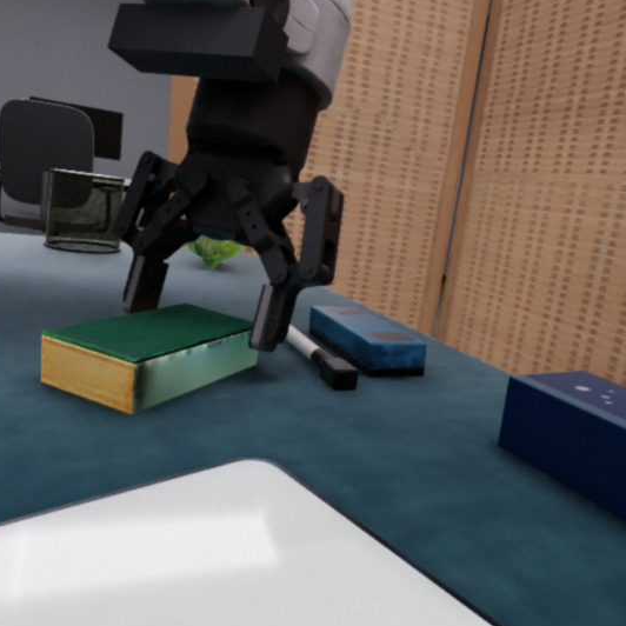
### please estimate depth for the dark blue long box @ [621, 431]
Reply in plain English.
The distance between the lens and the dark blue long box @ [621, 431] is 21.6 cm.

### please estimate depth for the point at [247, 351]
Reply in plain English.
The distance between the lens and the point at [247, 351] is 34.6 cm.

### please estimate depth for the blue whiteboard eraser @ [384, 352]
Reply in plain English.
The distance between the lens and the blue whiteboard eraser @ [384, 352] is 36.0 cm.

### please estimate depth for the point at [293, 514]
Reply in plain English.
The distance between the lens and the point at [293, 514] is 19.1 cm.

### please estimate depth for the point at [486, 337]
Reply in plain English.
The distance between the lens and the point at [486, 337] is 91.6 cm.

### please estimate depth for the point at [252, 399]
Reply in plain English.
The distance between the lens and the point at [252, 399] is 30.5 cm.

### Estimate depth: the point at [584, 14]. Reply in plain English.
The point at [584, 14] has a depth from the camera of 74.1 cm.

